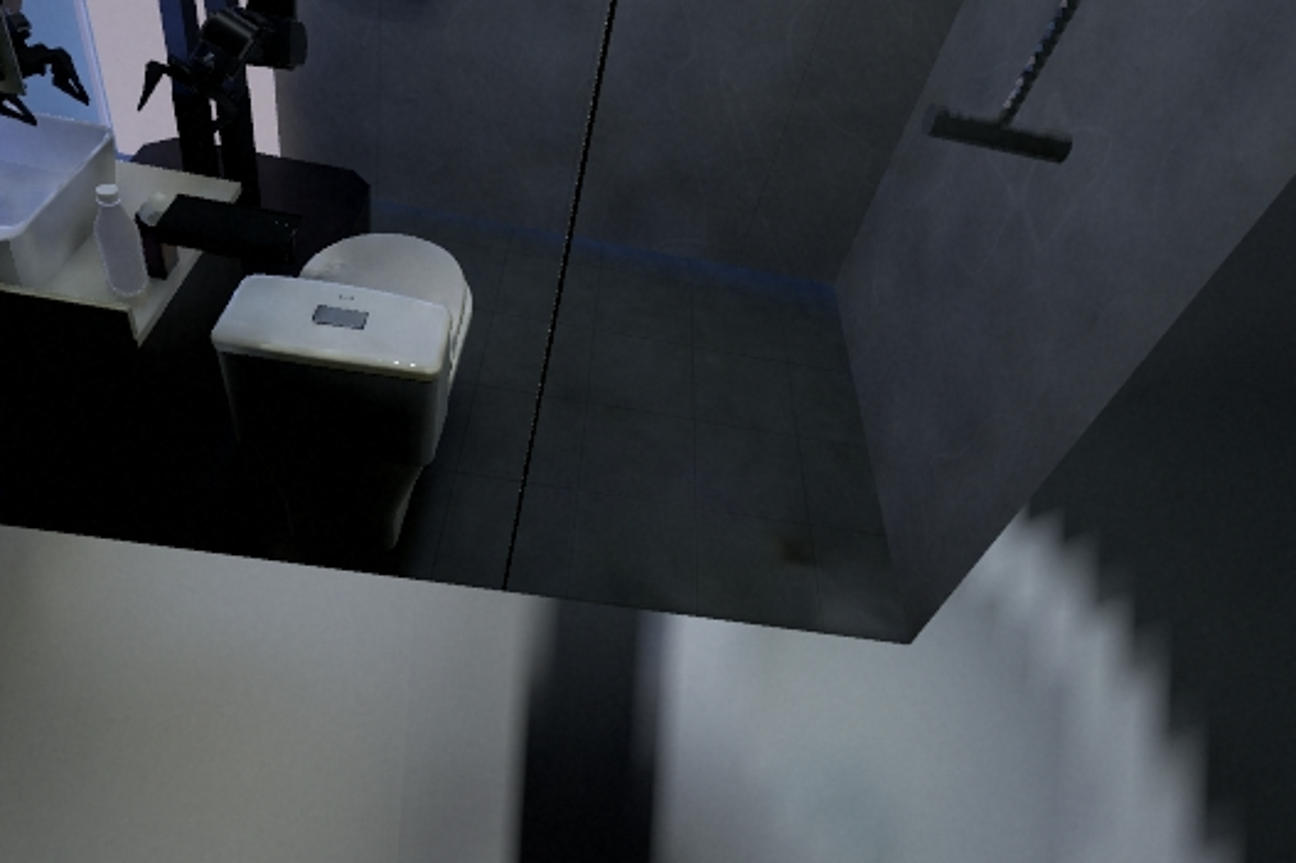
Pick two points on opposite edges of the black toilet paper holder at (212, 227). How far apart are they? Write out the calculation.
Actual size ≈ 19.3 cm
Edges: (159, 217), (294, 241)
Apparent size = √((294 - 159)² + (241 - 217)²) = 137 px
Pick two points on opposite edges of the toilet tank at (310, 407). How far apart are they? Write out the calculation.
Actual size ≈ 37.8 cm
Edges: (231, 411), (447, 402)
Apparent size = √((447 - 231)² + (411 - 402)²) = 216 px
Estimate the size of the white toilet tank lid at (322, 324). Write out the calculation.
Actual size ≈ 37.3 cm
Edges: (224, 310), (447, 342)
Apparent size = √((447 - 224)² + (342 - 310)²) = 225 px
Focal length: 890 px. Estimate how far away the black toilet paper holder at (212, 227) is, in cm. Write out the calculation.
Distance from the camera = focal length · actual size / apparent size = 890 · 19.3 / 137 = 125.4 cm
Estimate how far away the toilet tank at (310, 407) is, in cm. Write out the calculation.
Distance from the camera = focal length · actual size / apparent size = 890 · 37.8 / 216 = 155.8 cm
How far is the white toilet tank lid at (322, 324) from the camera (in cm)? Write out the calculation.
Distance from the camera = focal length · actual size / apparent size = 890 · 37.3 / 225 = 147.5 cm
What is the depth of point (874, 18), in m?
2.436
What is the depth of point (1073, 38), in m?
1.823
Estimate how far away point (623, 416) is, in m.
2.404
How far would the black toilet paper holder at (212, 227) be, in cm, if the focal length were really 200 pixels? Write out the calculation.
Distance from the camera = focal length · actual size / apparent size = 200 · 19.3 / 137 = 28.2 cm
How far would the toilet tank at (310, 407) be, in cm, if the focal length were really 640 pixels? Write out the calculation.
Distance from the camera = focal length · actual size / apparent size = 640 · 37.8 / 216 = 112.0 cm
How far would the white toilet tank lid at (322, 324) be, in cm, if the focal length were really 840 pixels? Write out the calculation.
Distance from the camera = focal length · actual size / apparent size = 840 · 37.3 / 225 = 139.3 cm
